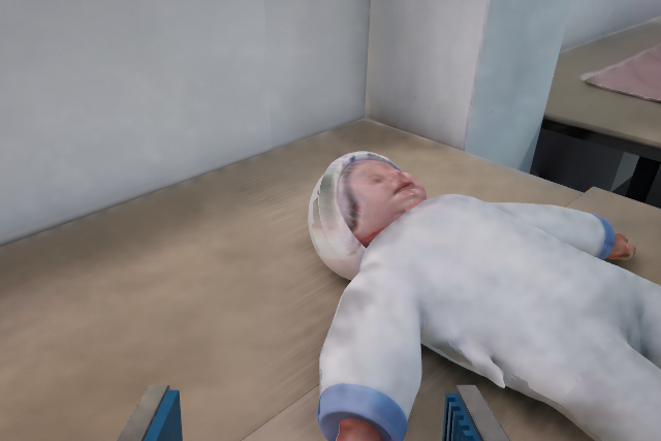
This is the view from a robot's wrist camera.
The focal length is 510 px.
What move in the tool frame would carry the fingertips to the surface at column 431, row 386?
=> right 98 millimeters, down 137 millimeters and forward 239 millimeters
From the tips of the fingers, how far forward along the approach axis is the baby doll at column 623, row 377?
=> 145 millimeters
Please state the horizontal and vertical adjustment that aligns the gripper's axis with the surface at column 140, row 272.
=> left 179 millimeters and down 91 millimeters
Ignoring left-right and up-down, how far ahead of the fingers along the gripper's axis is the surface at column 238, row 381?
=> 246 millimeters
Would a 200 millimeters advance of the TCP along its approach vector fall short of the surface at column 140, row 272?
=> yes
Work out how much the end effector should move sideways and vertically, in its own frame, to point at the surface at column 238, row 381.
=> left 58 millimeters and down 136 millimeters
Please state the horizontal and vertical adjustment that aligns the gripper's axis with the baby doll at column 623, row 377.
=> right 187 millimeters and down 73 millimeters
